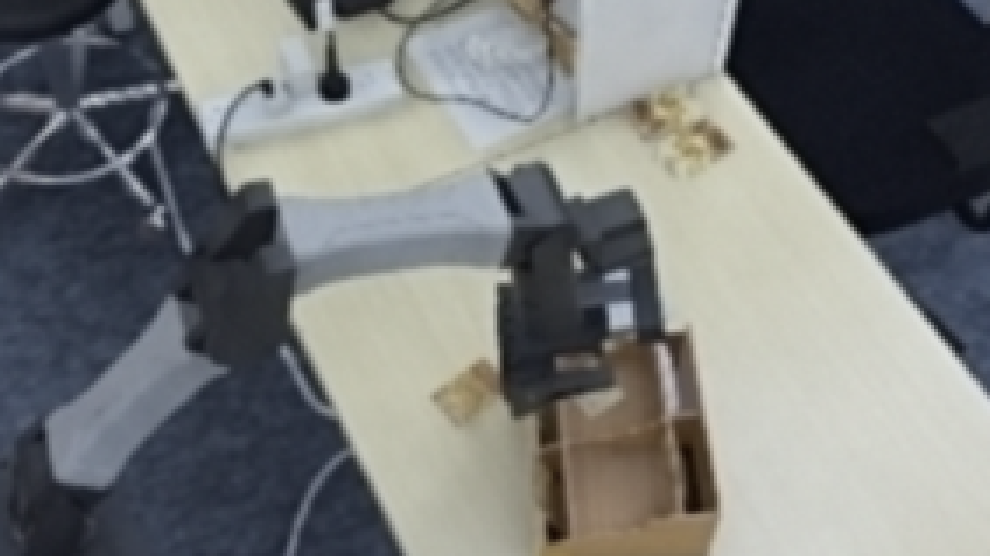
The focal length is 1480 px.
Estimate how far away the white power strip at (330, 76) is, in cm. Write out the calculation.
Real span ~ 14.6 cm
Edge pixels: (276, 44), (384, 109)
Apparent span = sqrt((384 - 276)**2 + (109 - 44)**2) = 126 px
Distance from the camera = focal length * real span / apparent span = 1480 * 14.6 / 126 = 171.5 cm
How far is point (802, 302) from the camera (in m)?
1.563
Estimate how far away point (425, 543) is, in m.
1.386
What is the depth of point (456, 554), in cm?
138.0
